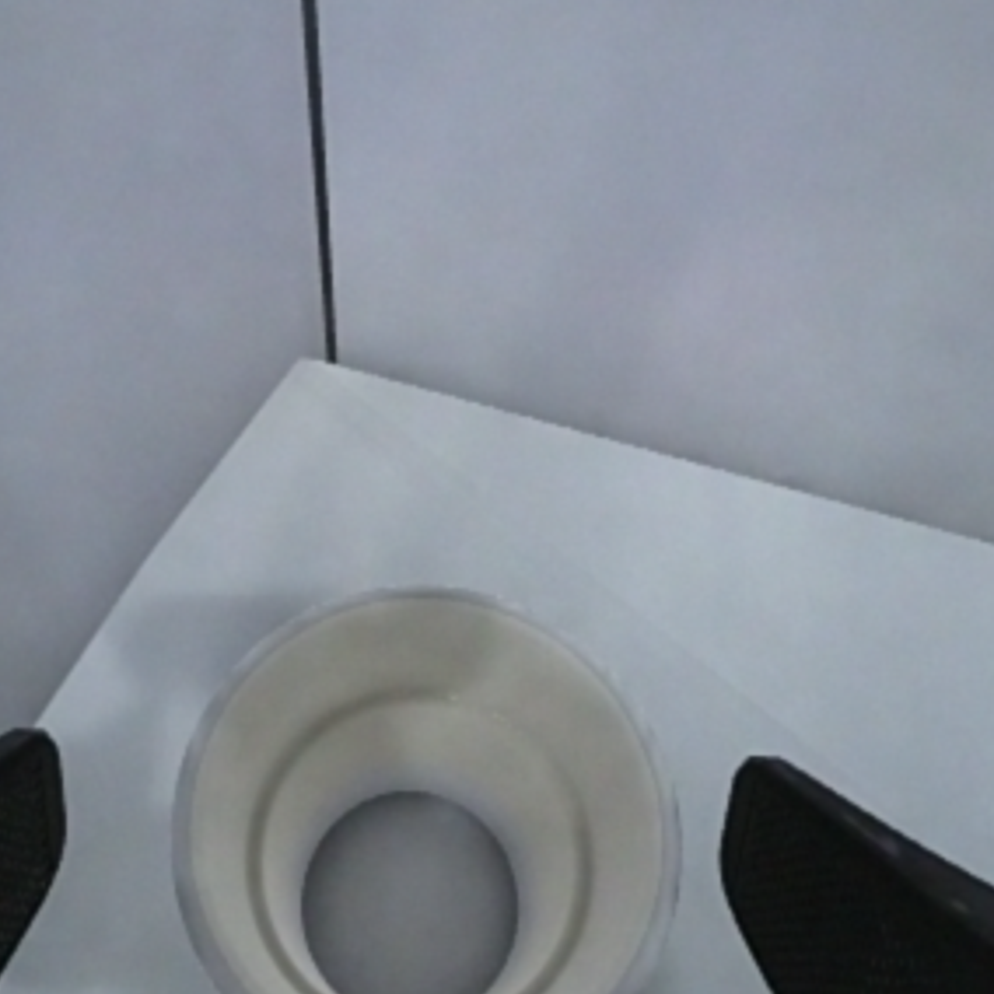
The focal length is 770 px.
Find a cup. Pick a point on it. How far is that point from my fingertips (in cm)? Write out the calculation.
Where the fingertips would meet: pixel (395, 798), depth ≈ 11.7 cm
Cup: pixel (484, 831), depth ≈ 18.1 cm
Ahead = object depth - fingertip depth = 18.1 - 11.7 = 6.4 cm
Right of the fingertips ≈ 2.0 cm
Down from the fingertips ≈ 2.8 cm
Total distance = sqrt(ahead^2 + right^2 + down^2) = sqrt(6.4^2 + 2.0^2 + 2.8^2) = 7.3 cm
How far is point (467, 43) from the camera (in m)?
0.205
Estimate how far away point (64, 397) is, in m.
0.178
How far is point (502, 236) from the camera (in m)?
0.244
